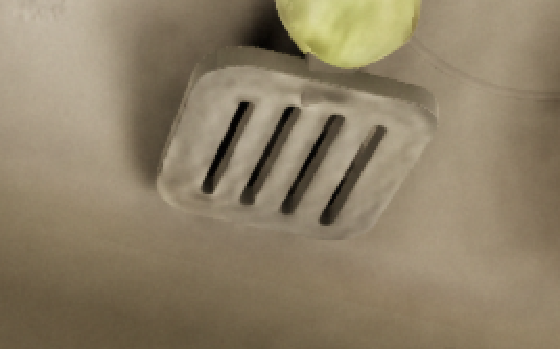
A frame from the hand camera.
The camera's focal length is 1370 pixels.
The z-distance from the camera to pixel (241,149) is 19 cm.
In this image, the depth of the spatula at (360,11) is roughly 18 cm.
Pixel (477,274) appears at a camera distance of 22 cm.
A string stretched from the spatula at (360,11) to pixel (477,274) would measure 6 cm.
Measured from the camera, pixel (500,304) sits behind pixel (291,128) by 3 cm.
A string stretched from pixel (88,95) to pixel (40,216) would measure 2 cm.
